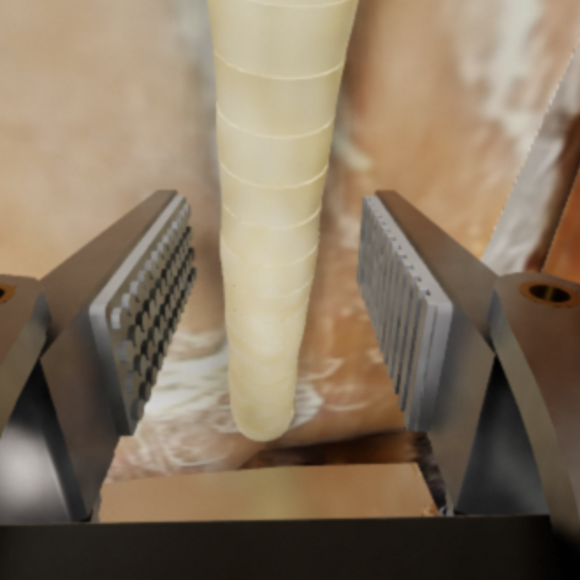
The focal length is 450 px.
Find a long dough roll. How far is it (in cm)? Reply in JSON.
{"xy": [271, 276], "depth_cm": 11.1}
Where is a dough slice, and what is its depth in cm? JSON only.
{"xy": [283, 304], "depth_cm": 12.0}
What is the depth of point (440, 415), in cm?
6.2
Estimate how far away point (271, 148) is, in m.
0.086
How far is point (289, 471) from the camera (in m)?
0.182
